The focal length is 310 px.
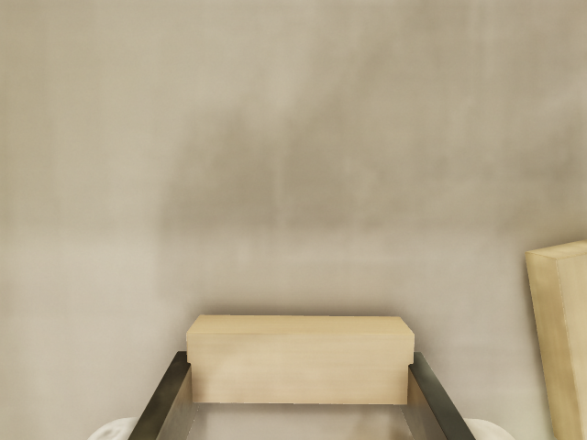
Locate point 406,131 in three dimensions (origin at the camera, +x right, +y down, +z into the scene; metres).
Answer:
(0.043, -0.033, 0.116)

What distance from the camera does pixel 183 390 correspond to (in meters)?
0.097

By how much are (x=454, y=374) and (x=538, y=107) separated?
0.107 m

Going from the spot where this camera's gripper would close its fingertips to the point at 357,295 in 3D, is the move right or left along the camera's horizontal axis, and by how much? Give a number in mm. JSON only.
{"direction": "right", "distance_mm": 23}

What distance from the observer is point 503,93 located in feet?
0.377

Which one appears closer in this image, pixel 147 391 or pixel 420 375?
pixel 420 375

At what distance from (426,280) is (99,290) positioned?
0.128m

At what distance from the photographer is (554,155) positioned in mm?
116

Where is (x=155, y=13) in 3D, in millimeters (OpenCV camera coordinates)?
(-51, -76, 114)

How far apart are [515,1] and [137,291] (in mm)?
179

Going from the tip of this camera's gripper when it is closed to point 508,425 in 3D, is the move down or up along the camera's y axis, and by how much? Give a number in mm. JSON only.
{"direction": "down", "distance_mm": 28}

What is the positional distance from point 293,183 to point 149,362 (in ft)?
0.299

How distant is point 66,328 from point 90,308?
13mm

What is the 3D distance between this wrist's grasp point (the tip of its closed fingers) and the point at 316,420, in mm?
27

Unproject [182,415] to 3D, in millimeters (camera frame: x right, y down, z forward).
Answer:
(-34, 61, 96)

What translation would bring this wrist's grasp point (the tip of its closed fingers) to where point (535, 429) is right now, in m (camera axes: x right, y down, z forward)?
(0.095, 0.029, 0.001)

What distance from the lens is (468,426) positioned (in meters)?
0.083

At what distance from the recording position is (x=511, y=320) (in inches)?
4.75

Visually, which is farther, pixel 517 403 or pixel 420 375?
pixel 517 403

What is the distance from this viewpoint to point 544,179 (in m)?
0.117

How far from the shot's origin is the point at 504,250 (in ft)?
0.390

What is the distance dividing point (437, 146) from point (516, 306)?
70 mm

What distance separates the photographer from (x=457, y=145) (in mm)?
116

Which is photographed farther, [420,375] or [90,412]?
[90,412]

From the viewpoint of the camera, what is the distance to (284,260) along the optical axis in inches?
4.70
